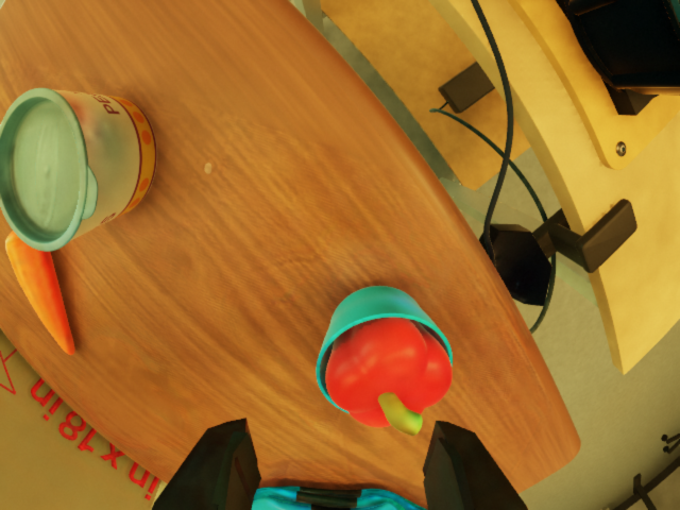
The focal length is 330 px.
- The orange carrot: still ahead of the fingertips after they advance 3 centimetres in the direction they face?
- yes
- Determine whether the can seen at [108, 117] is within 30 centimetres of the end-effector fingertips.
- yes
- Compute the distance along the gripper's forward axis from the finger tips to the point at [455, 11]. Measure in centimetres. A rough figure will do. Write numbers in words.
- ten centimetres
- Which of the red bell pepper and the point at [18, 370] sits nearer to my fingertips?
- the red bell pepper
